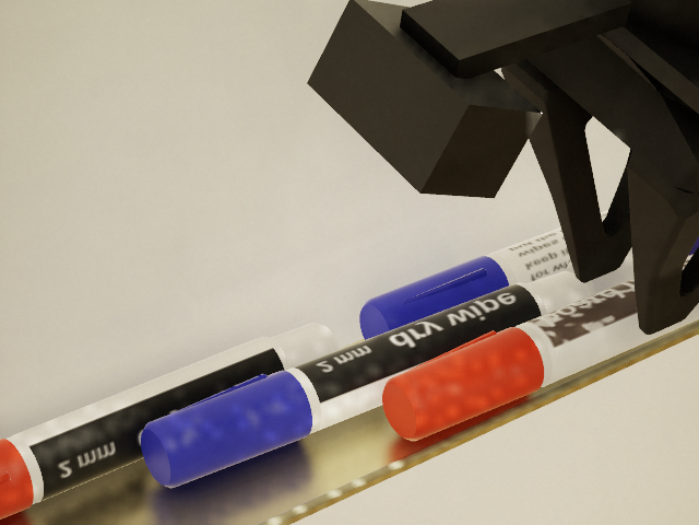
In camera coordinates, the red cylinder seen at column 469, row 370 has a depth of 50.1 centimeters.
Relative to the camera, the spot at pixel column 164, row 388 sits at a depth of 49.6 centimeters.
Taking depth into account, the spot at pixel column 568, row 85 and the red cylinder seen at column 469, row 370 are 8.1 centimeters apart.
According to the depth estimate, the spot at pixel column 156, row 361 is 50.6 centimeters from the camera.
